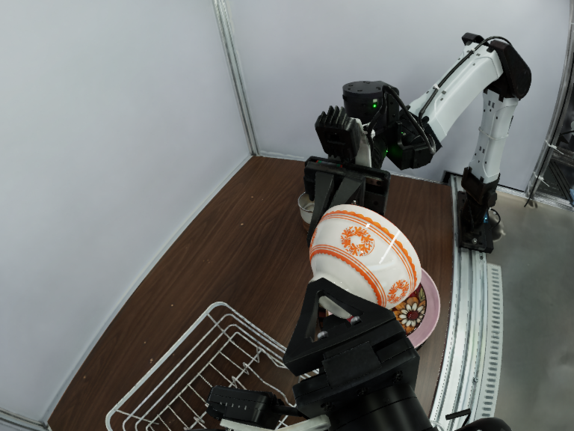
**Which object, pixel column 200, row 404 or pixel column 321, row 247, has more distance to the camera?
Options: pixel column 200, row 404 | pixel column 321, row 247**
pixel column 200, row 404

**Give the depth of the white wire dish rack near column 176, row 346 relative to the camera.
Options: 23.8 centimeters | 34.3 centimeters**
34.3 centimeters

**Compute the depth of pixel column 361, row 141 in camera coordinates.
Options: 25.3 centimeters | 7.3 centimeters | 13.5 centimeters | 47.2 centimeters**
25.3 centimeters

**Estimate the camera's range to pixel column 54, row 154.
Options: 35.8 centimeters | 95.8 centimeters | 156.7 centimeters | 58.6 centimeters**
35.8 centimeters

